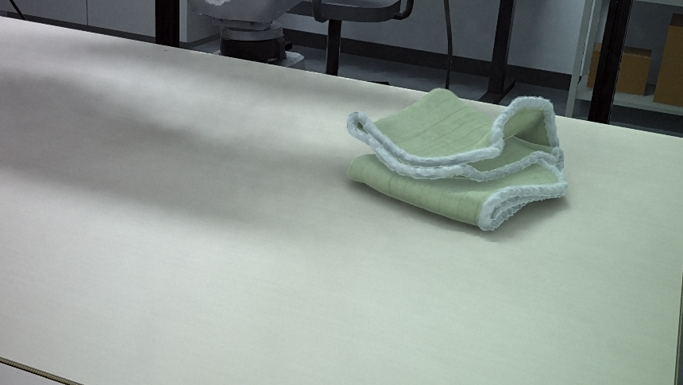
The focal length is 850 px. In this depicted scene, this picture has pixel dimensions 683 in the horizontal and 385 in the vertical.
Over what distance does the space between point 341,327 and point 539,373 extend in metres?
0.108

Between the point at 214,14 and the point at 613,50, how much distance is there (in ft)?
2.895

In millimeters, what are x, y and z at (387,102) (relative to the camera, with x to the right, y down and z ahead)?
(48, -94, 889)

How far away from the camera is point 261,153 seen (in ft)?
2.346

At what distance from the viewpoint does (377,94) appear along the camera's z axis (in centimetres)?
91.5

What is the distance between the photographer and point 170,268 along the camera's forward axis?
1.694 ft

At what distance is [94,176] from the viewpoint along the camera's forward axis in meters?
0.641

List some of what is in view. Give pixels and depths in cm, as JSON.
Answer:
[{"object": "green towel", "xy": [448, 143], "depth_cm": 68.7}]

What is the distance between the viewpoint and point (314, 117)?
82.1cm

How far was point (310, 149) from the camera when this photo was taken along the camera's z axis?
735 mm

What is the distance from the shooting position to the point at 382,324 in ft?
1.551

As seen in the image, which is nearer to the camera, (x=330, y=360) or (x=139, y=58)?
(x=330, y=360)

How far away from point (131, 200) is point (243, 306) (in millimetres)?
168

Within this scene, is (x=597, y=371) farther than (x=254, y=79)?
No

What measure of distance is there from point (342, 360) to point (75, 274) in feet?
0.566

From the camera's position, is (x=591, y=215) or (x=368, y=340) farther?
(x=591, y=215)

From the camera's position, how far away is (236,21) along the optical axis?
1.144 m

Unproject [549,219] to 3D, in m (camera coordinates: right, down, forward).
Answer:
(0.154, 0.020, 0.630)
